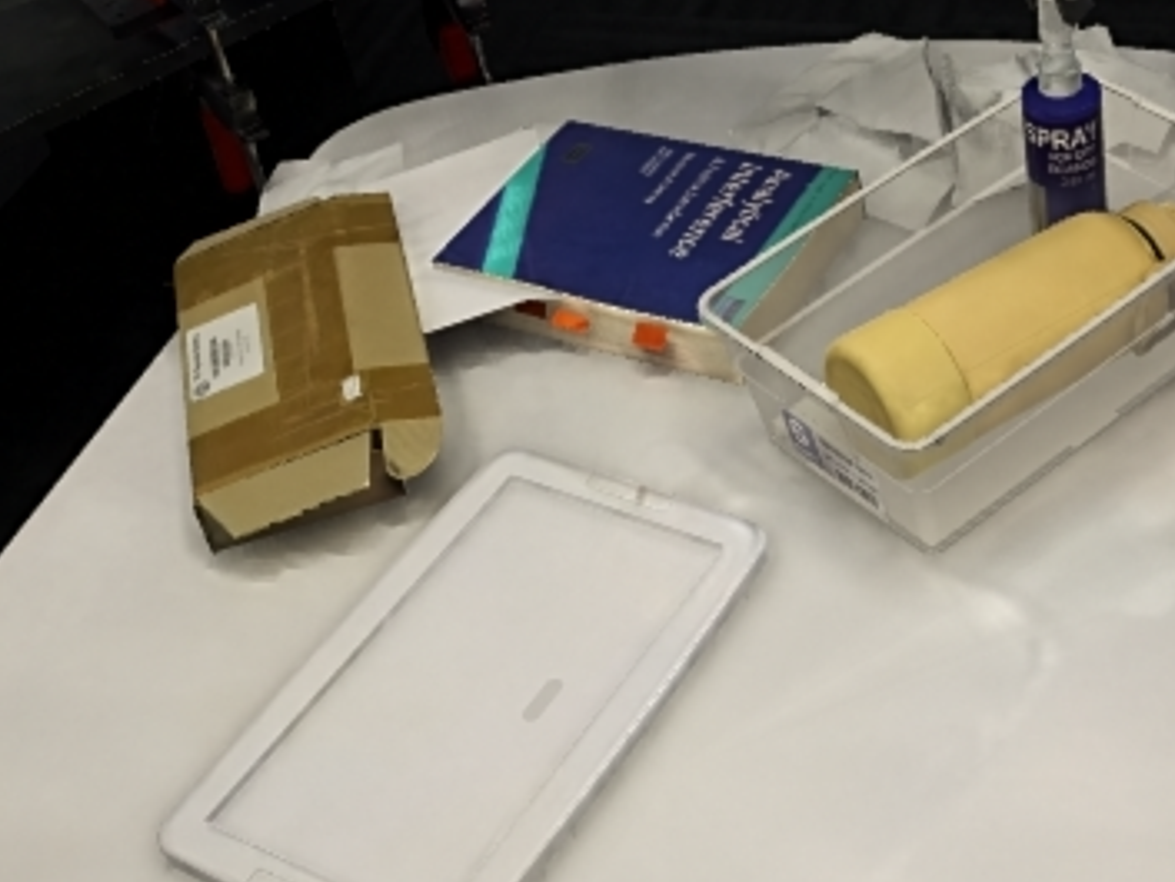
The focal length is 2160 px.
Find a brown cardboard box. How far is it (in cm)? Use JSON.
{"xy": [314, 317], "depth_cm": 142.6}
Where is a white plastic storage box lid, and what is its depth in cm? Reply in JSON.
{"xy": [417, 743], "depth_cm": 119.7}
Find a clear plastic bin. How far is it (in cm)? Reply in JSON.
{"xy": [1083, 377], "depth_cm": 126.6}
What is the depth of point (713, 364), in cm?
140.7
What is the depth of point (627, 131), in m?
1.586
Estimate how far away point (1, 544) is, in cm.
245.5
